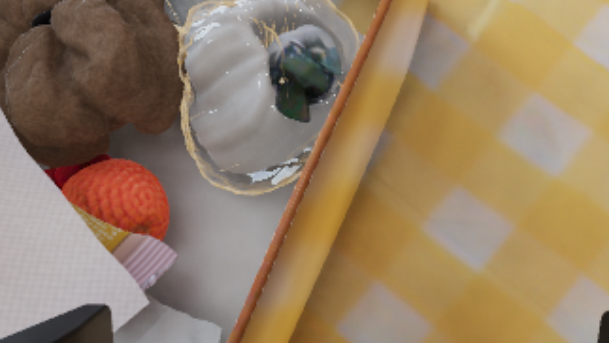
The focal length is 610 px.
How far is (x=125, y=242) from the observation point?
0.695 feet

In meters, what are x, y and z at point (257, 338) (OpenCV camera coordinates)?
(-0.012, 0.042, 0.155)

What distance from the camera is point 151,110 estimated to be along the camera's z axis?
0.746ft

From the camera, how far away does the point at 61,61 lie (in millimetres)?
216

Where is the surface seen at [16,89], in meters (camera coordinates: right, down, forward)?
(-0.098, -0.028, 0.208)

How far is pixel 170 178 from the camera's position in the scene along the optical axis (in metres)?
0.264

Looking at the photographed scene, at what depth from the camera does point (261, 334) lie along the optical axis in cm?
15.7

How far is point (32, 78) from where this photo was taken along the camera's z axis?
0.206 metres

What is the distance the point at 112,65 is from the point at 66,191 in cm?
5.5

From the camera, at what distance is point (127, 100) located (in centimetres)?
21.4

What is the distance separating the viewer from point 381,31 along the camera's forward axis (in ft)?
0.528

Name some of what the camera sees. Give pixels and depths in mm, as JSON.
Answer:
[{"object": "brown hair accessory", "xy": [115, 53], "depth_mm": 200}]
